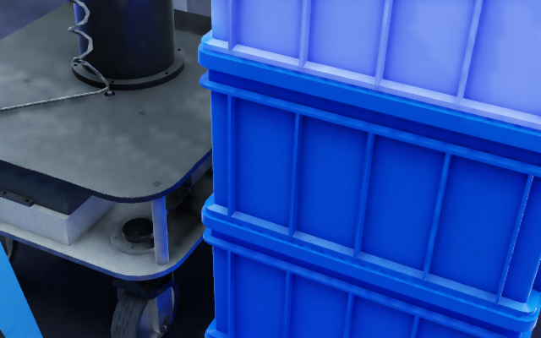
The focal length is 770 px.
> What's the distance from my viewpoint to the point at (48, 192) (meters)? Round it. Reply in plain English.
In this image, the depth of the point at (48, 192) is roughly 1.2 m.
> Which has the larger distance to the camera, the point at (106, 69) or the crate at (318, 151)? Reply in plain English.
Between the point at (106, 69) and the crate at (318, 151), the greater distance from the camera belongs to the point at (106, 69).
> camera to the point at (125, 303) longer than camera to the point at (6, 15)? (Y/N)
N
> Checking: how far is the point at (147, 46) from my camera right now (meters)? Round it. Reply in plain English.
The estimated depth of the point at (147, 46) from the camera is 1.3 m.
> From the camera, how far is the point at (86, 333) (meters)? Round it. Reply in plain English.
The distance between the lens and the point at (86, 333) is 1.4 m.
